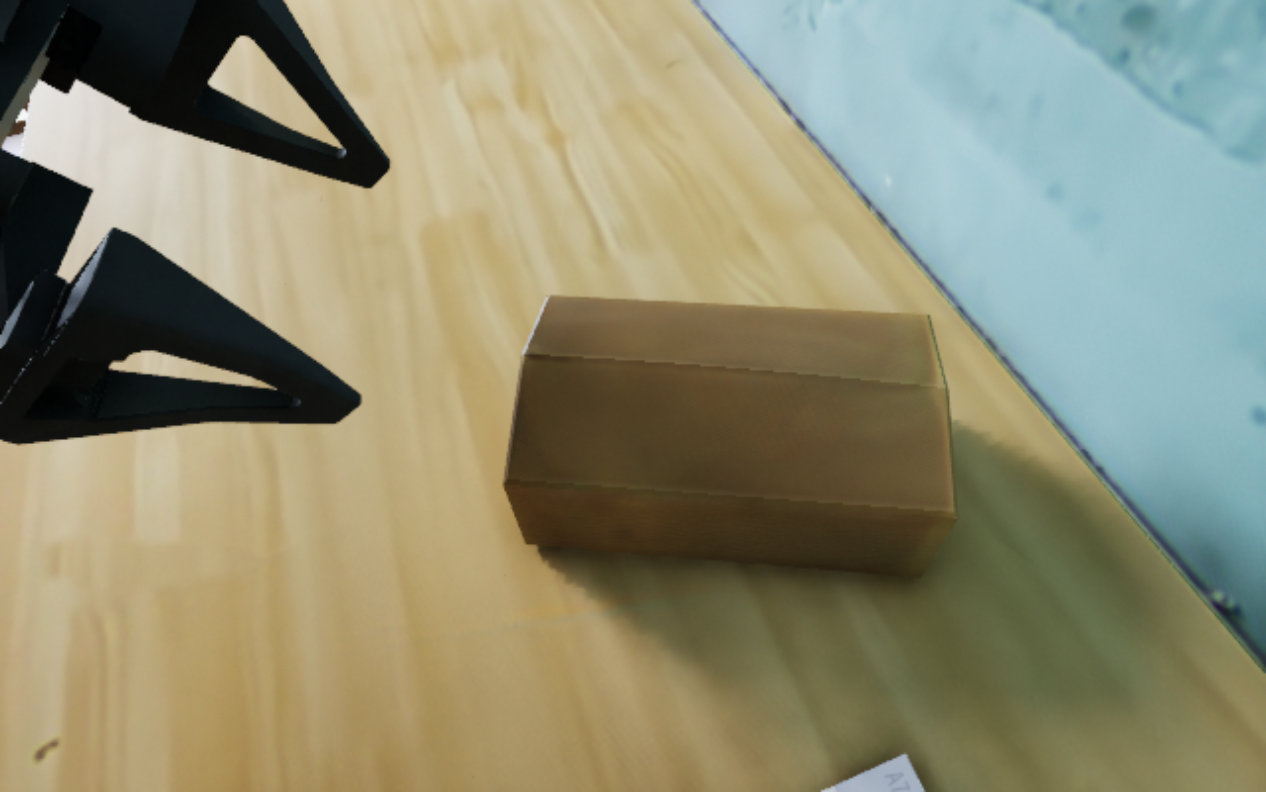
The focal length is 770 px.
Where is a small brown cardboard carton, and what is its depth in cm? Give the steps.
Location: (649, 379)
Edge pixels: (512, 412), (953, 448)
Size in pixels = √((953 − 512)² + (448 − 412)²) = 442 px
True size ≈ 14.8 cm
Depth = focal length × true size ÷ size in pixels = 770 × 14.8 ÷ 442 = 25.8 cm
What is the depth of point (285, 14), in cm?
23.9
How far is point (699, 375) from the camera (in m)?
0.265
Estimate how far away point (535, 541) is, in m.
0.295
